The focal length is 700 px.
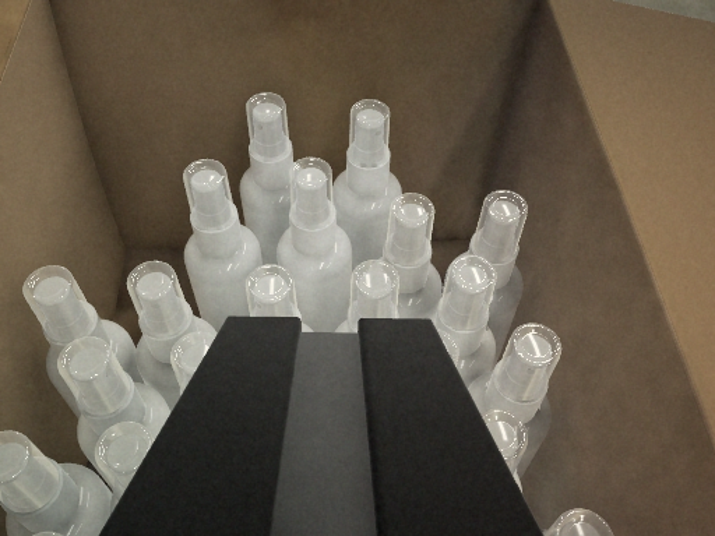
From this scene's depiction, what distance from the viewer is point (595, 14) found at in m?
0.327

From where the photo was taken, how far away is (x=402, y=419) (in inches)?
1.70

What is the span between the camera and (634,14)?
0.337 m

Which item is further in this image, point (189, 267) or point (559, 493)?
point (189, 267)

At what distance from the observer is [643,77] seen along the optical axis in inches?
11.93

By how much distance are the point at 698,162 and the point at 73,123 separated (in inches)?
12.00

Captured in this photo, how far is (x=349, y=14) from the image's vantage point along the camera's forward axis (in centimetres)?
34.2

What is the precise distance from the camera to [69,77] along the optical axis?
0.364 m

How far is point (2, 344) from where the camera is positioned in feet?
0.922

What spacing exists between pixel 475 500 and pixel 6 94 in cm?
29.5

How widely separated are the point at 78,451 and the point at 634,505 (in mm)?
283

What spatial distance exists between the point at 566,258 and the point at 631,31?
11.4cm

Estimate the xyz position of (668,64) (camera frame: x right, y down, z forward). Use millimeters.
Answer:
(141, -92, 315)

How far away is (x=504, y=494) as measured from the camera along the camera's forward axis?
3.5cm

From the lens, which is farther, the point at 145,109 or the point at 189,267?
the point at 145,109

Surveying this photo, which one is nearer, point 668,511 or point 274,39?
point 668,511

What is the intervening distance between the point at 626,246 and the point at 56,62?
0.911 ft

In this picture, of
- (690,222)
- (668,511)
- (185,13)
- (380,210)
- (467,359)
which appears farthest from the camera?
(380,210)

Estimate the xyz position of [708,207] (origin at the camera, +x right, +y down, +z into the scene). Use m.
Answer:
(0.130, -0.023, 0.258)

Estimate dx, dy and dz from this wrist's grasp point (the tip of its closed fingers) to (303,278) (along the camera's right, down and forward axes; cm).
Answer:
(-2.4, -1.3, 28.4)

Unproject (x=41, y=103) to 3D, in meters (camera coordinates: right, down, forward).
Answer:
(-0.146, -0.076, 0.321)

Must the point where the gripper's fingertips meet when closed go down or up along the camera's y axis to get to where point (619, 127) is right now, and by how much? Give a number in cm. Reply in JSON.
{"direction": "up", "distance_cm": 7.4}

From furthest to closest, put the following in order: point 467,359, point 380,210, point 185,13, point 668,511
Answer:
point 380,210, point 185,13, point 467,359, point 668,511

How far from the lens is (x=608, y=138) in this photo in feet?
0.885

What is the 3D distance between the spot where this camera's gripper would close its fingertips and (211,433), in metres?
0.026

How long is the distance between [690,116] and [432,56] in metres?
0.133

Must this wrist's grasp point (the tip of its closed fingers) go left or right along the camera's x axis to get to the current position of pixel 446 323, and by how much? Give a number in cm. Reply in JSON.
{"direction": "right", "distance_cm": 4.1}
